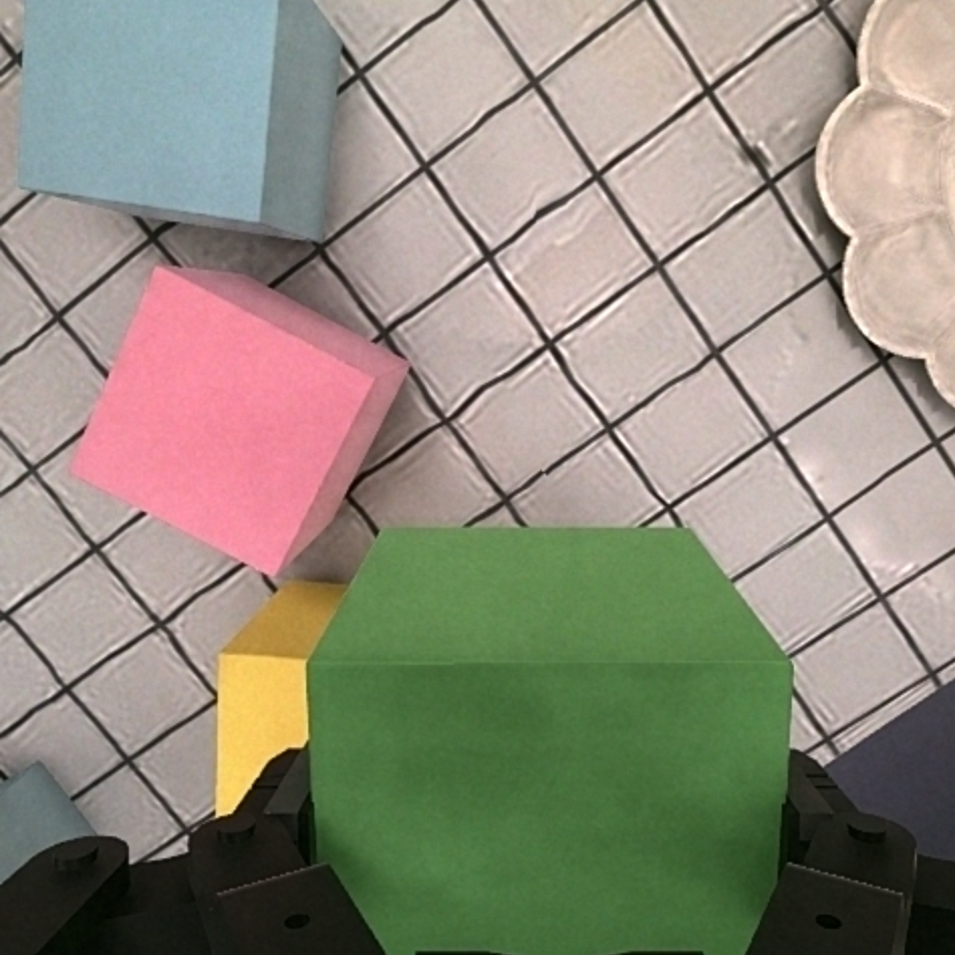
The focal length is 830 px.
Operator: Tool tip moves 100 millimetres along its heading. Still short of the blue cube at (232, 89) afterwards?
Robot: nope
Operator: Camera view: the pink cube at (266, 436) left or right of the gripper?
Robot: left
Operator: How far ahead of your fingertips is the pink cube at (266, 436), counting only the way the gripper faces in mm? Number only.
Robot: 93
Operator: From the camera's perspective on the wrist, up or down to point at the pink cube at (266, 436)?
Robot: up
Operator: How far to the left or right of where the gripper is pointing is the blue cube at (232, 89) in mm?
Robot: left 82
